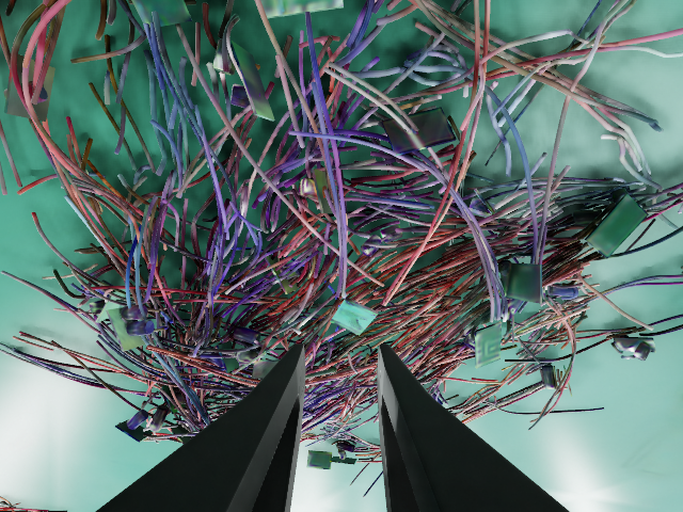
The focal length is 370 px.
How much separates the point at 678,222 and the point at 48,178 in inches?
11.57

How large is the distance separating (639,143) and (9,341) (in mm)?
371

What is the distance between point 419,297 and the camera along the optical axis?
0.652 ft

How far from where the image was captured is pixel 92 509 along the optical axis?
0.509 metres

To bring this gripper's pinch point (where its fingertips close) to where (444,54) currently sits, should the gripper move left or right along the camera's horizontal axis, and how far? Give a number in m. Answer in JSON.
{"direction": "right", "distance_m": 0.035}

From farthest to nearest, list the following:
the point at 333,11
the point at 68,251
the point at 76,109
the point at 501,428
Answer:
the point at 501,428 > the point at 68,251 > the point at 76,109 > the point at 333,11

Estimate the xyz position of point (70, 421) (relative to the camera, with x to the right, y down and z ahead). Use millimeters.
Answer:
(-230, 142, 333)

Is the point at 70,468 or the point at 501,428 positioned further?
the point at 70,468

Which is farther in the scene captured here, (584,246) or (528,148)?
(584,246)

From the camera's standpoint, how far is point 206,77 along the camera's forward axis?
140mm

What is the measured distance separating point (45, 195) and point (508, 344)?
27.3cm

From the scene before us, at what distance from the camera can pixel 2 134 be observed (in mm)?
154

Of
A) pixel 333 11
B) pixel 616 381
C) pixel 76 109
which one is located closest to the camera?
pixel 333 11

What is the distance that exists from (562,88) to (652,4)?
3.9 cm

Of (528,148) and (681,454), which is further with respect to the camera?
(681,454)

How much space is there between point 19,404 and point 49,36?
0.311 m

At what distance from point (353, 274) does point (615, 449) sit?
0.393 metres

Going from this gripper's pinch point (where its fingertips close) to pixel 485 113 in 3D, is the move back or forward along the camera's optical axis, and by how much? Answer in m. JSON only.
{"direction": "forward", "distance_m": 0.029}

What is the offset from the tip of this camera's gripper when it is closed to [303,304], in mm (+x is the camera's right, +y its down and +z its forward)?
(-16, -11, 46)

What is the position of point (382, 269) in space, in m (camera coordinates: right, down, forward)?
(0.020, 0.006, 0.174)

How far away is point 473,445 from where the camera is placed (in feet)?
0.200

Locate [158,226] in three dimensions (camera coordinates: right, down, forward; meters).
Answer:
(-0.079, -0.013, 0.167)

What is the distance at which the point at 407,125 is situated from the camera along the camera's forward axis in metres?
0.124

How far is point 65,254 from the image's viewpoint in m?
0.201

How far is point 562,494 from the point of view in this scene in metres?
0.474

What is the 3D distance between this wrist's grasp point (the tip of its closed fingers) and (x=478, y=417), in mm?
262

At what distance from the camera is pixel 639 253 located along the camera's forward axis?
0.191 meters
